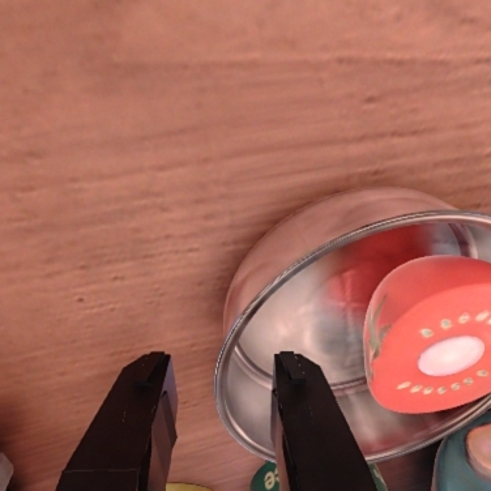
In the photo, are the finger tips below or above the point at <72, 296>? Below.
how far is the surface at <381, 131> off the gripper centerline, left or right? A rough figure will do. Right 4 centimeters.
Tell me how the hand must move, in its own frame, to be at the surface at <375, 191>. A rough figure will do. Right 4 centimeters, then up 5 centimeters, then forward 3 centimeters.
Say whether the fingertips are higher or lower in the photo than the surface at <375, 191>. Lower.
